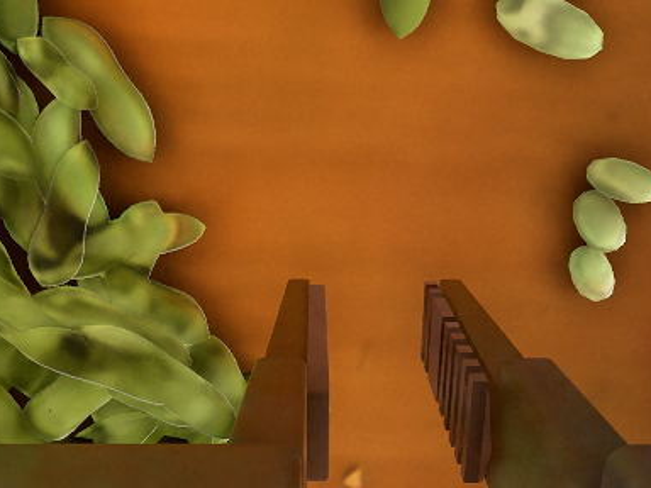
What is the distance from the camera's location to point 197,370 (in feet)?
0.496

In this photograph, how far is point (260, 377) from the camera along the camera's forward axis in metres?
0.071

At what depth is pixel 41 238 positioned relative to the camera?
13.1 centimetres

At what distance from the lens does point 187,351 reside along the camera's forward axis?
0.488 feet

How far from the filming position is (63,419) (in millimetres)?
145

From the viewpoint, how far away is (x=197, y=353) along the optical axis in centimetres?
15.1

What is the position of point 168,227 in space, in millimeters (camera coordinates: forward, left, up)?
(140, 37, 4)

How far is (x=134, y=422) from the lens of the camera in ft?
0.496

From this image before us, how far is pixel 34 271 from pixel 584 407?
11.6 centimetres

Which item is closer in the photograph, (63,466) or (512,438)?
(63,466)

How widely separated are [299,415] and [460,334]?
37mm

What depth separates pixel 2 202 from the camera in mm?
132

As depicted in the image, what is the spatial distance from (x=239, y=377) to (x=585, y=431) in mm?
107

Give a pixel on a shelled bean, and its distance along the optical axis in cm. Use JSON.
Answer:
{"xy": [575, 34], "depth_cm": 12.9}

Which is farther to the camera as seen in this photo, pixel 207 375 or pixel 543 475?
pixel 207 375

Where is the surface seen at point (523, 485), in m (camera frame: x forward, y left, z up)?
(0.068, -0.022, -0.027)

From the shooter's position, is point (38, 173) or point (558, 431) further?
point (38, 173)
